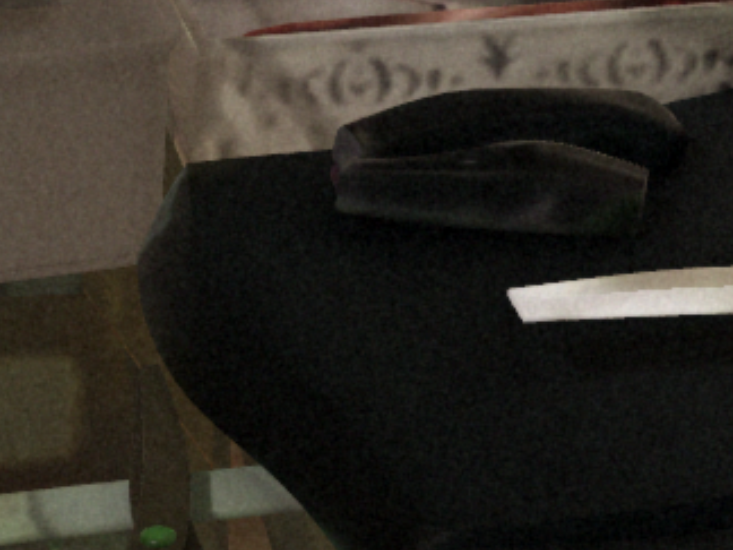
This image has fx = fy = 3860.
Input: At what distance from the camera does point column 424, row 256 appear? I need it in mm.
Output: approx. 978 mm
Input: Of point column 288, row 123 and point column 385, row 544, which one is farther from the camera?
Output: point column 288, row 123
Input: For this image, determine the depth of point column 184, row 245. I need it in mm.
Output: approx. 995 mm
